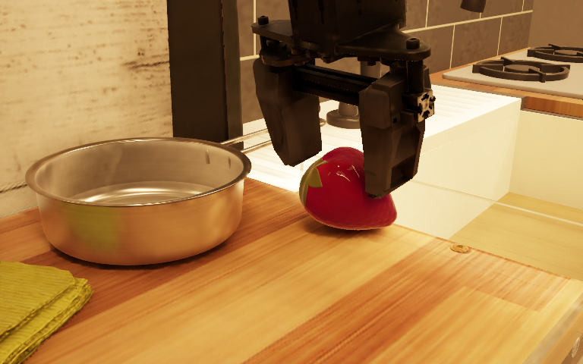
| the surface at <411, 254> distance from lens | 0.283 metres |
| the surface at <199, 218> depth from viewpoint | 0.265 metres |
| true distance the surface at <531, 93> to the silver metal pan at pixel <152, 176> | 0.403 metres |
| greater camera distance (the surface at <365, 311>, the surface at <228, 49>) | The surface at <228, 49> |
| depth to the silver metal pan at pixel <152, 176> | 0.341 metres |
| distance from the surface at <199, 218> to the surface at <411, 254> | 0.093 metres |
